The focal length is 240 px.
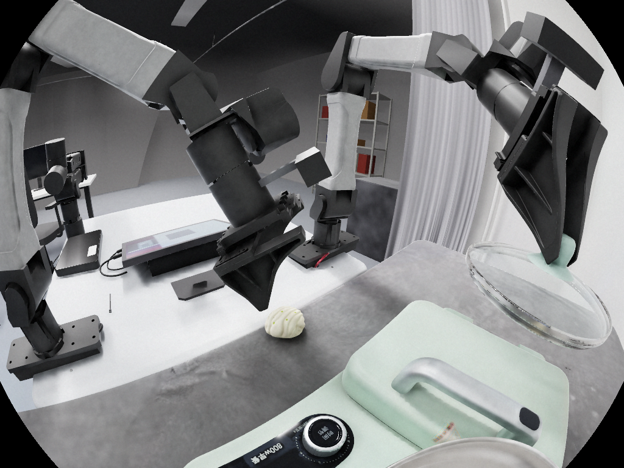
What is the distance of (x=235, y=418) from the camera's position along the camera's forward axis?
193mm

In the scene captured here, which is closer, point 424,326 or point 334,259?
point 424,326

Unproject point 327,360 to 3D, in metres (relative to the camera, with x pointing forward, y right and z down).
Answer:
(0.287, 0.021, 0.169)

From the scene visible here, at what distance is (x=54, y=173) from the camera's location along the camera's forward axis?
0.967ft

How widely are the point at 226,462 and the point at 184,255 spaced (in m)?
0.40

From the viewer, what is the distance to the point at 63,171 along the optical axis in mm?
328

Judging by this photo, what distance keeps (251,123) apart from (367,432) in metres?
0.31

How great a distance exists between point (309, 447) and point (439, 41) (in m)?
0.43

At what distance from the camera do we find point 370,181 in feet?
6.83

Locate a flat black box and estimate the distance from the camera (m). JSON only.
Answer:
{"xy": [73, 257], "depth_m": 0.354}

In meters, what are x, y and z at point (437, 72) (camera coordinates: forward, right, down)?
(0.236, 0.168, -0.216)

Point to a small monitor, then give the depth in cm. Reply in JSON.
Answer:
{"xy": [166, 245], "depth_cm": 40.7}

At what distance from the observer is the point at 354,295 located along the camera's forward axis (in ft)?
1.40

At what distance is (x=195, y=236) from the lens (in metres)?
0.46

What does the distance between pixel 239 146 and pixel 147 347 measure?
0.30m

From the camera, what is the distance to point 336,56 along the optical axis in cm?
35.3

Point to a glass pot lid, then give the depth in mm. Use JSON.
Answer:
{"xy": [512, 280], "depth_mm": 114}

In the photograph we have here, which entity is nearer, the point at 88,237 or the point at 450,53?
the point at 450,53

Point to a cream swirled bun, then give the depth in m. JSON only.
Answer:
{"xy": [290, 317], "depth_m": 0.314}

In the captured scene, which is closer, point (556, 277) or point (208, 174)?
point (556, 277)

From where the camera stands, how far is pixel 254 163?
0.70 metres
